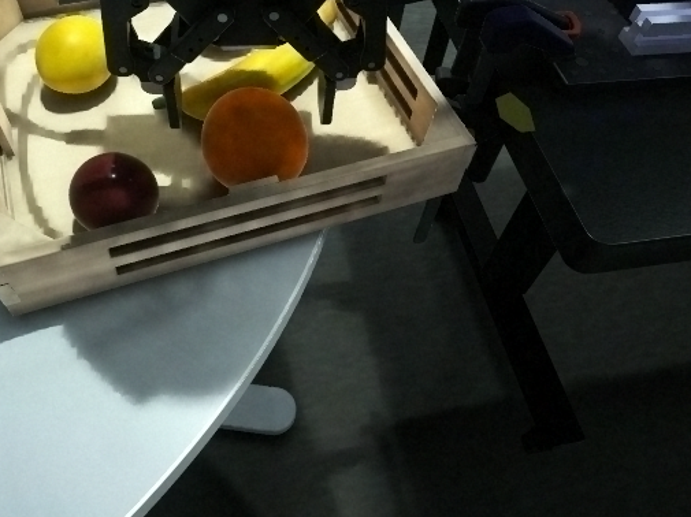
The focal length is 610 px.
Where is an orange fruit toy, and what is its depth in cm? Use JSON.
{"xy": [251, 116], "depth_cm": 37.1}
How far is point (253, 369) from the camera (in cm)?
35.7
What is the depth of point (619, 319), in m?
1.238
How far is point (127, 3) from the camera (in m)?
0.298
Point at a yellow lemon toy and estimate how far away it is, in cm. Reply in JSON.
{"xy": [80, 38], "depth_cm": 42.9}
